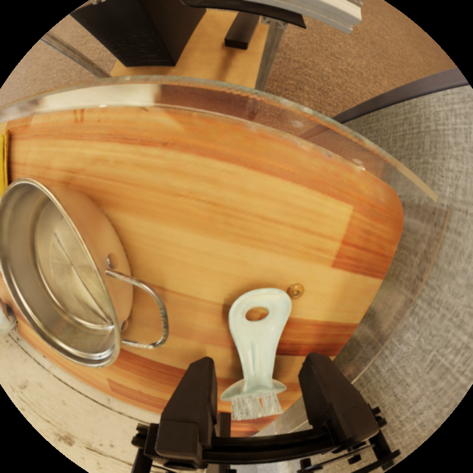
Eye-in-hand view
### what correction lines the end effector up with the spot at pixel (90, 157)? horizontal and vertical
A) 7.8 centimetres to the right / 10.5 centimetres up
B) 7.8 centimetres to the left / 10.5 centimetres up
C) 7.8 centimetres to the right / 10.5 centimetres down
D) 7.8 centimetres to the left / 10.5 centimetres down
B

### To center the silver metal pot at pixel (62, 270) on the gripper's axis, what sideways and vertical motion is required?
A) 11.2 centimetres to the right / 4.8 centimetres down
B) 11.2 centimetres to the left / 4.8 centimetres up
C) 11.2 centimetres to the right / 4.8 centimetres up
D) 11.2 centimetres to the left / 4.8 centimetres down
B

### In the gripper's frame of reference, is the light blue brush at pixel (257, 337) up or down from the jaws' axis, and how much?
1.7 centimetres up

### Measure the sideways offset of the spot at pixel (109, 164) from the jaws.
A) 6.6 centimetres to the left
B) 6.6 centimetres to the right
A

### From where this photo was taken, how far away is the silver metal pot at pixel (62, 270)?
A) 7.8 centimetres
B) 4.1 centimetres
A

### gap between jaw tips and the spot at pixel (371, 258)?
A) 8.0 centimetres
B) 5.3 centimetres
A

